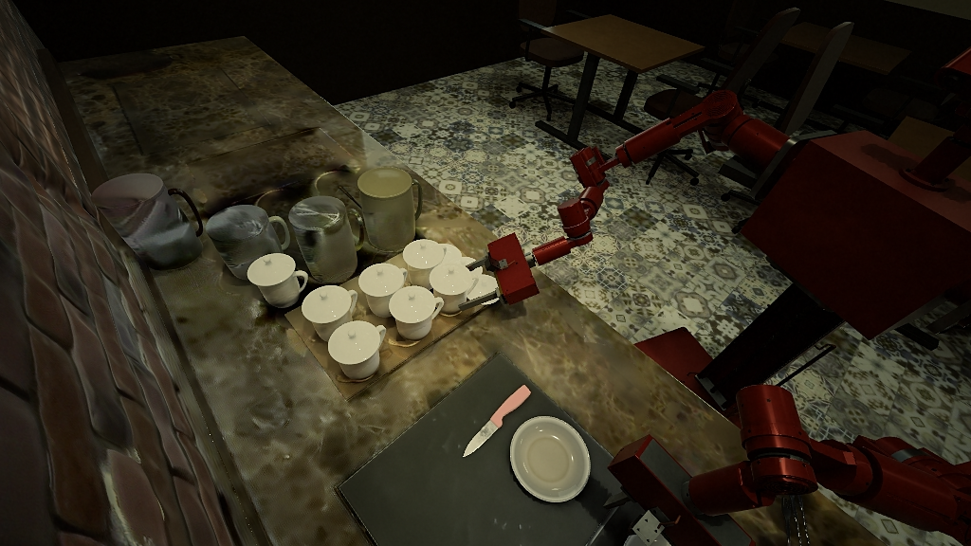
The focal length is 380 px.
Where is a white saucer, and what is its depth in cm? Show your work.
Pixel: (549, 460)
Opposite edges: (515, 476), (583, 442)
Apparent size = sqrt((583 - 515)**2 + (476 - 442)**2) = 76 px
True size ~ 14.6 cm
Distance = focal length * true size / apparent size = 380 * 14.6 / 76 = 73.0 cm
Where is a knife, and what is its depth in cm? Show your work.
Pixel: (474, 445)
Opposite edges: (464, 456), (527, 387)
Apparent size = sqrt((527 - 464)**2 + (456 - 387)**2) = 93 px
True size ~ 18.4 cm
Distance = focal length * true size / apparent size = 380 * 18.4 / 93 = 75.2 cm
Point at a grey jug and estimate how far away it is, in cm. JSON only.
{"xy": [139, 196], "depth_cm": 82.6}
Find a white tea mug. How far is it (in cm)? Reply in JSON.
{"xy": [281, 292], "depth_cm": 85.8}
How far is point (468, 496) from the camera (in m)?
0.669
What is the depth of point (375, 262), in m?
1.027
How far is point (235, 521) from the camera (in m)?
0.578
